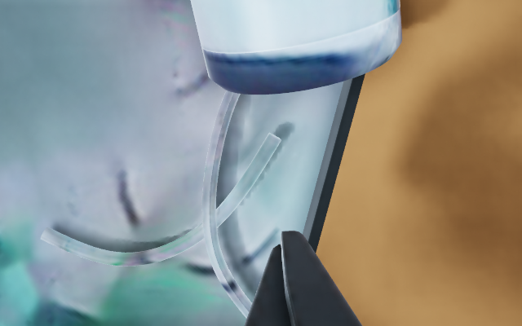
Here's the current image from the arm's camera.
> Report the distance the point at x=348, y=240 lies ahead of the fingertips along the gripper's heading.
2.6 cm
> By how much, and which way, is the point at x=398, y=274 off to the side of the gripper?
right by 2.6 cm
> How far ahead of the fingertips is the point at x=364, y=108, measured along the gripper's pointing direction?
3.9 cm
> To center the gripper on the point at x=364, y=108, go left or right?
right
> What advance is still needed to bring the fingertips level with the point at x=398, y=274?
2.1 cm
